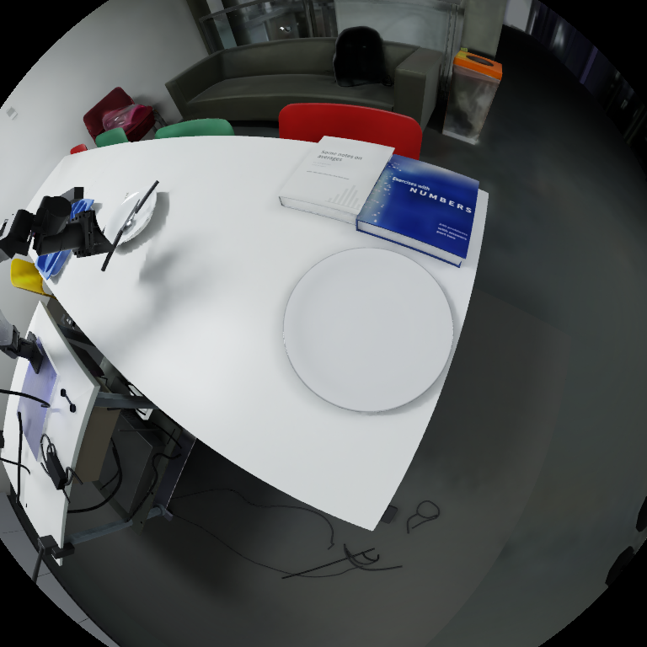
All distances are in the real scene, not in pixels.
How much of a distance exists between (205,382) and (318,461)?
0.795 ft

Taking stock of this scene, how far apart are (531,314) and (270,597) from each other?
2014mm

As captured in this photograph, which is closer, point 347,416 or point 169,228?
point 347,416

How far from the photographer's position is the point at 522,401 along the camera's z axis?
3.287 ft

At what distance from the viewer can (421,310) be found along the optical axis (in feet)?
1.43

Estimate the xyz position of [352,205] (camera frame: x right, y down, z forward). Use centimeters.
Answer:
(5.7, -23.0, 48.4)

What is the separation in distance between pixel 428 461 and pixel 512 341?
706 mm

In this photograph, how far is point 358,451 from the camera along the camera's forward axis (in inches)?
15.23

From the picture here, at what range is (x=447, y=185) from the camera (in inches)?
18.81

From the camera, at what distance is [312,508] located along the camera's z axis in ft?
3.24

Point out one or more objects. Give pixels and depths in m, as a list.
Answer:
- blue book [399, 212]: 0.467 m
- white round plate [380, 338]: 0.433 m
- white book [349, 164]: 0.523 m
- yellow chair [26, 273]: 0.848 m

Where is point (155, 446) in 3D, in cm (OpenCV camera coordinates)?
(-61.8, 45.1, 77.8)

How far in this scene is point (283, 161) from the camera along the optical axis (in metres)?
0.60

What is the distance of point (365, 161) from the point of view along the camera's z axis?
522 millimetres

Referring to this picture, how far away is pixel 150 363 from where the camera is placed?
1.561 ft

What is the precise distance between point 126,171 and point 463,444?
1837 mm
